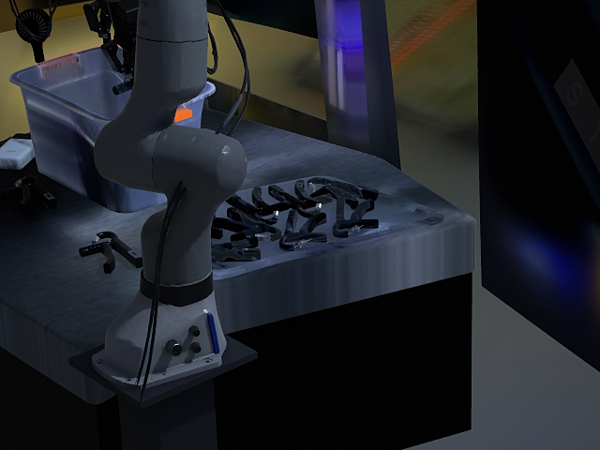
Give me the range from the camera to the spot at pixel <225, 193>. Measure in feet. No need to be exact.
9 feet
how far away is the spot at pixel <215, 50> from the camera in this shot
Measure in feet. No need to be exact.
11 feet
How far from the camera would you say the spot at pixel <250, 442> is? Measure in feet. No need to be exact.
11 feet
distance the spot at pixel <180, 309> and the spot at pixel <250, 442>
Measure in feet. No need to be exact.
2 feet
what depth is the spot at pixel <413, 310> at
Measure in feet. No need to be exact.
11 feet
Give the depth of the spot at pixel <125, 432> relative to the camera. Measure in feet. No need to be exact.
10 feet
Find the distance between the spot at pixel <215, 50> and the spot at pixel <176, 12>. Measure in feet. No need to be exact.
2 feet
